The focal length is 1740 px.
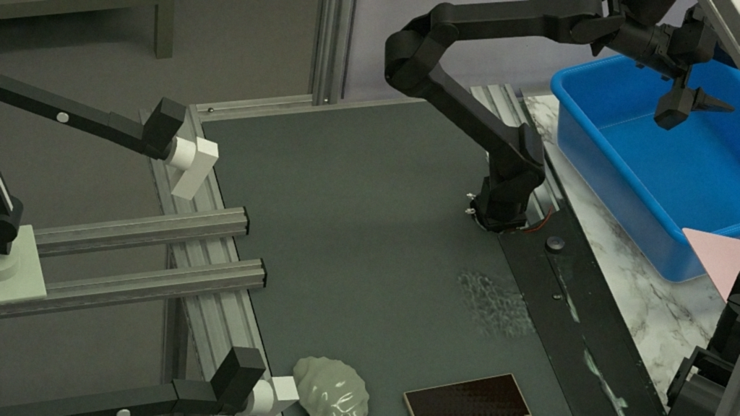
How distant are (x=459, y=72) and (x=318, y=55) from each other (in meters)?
0.248

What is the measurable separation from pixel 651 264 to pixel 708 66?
15.25 inches

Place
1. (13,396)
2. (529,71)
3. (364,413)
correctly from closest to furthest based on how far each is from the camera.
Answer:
(364,413) < (529,71) < (13,396)

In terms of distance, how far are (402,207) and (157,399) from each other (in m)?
0.850

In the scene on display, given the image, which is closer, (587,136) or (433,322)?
(433,322)

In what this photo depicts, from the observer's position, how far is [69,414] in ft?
5.943

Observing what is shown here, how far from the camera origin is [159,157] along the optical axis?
223.4 cm

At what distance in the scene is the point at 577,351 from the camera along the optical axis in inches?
96.82

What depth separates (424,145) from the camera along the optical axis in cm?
273.1

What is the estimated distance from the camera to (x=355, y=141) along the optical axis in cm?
272.0

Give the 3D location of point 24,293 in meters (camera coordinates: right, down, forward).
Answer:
(-0.470, 0.116, 2.371)

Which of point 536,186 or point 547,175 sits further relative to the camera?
point 547,175

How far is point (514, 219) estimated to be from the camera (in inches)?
102.76

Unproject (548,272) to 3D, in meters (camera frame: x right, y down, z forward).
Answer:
(0.263, 0.095, 2.561)

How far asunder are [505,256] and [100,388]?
3.389 feet

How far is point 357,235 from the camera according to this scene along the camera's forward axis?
2577 mm

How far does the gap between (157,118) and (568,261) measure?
0.713 m

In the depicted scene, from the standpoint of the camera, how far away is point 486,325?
2.480m

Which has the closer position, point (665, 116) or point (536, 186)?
point (665, 116)

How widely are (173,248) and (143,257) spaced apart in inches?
40.20

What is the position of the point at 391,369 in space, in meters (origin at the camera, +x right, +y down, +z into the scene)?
(0.029, 0.222, 2.403)

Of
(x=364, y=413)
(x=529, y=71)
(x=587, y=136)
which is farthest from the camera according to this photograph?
(x=529, y=71)

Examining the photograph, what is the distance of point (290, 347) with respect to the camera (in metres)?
2.410
